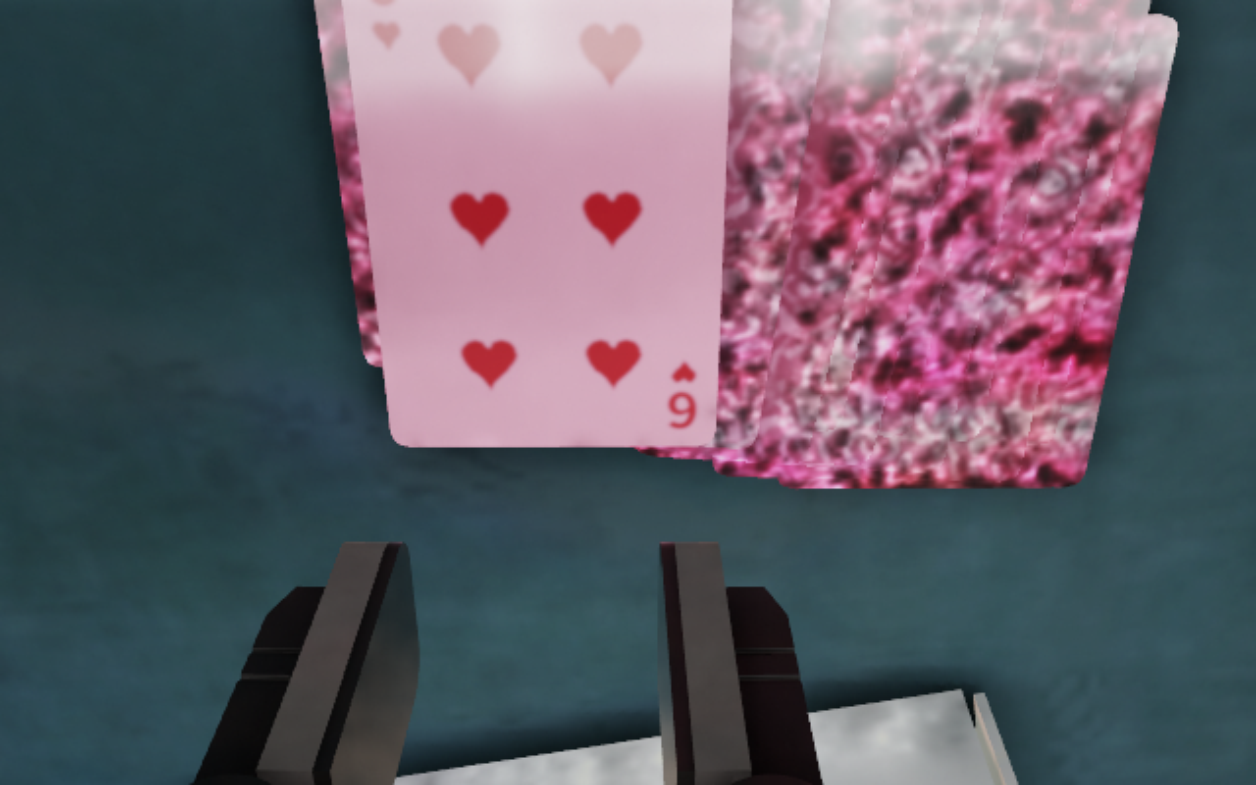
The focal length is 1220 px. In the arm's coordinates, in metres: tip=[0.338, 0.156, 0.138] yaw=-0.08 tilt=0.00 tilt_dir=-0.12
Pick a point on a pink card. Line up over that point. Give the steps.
Pink card: pixel (342, 79)
Spot straight below the gripper: (560, 344)
Gap right in the picture ≈ -0.032 m
Gap up in the picture ≈ 0.045 m
Picture right, in the arm's axes = (cos(yaw), sin(yaw)) = (cos(-0.08), sin(-0.08)) = (0.997, -0.080)
Picture up, in the arm's axes = (-sin(yaw), cos(yaw)) = (0.080, 0.997)
Move = gap right × picture right + gap up × picture up = -0.032 × (0.997, -0.080) + 0.045 × (0.080, 0.997) = (-0.028, 0.047) m
New position = tip + move = (0.338, 0.156) + (-0.028, 0.047) = (0.310, 0.203) m
Distance to move = √((-0.028)² + 0.047²) = 0.055 m
Already lined up (within 0.02 m)? 0.055 ≥ 0.02, so no
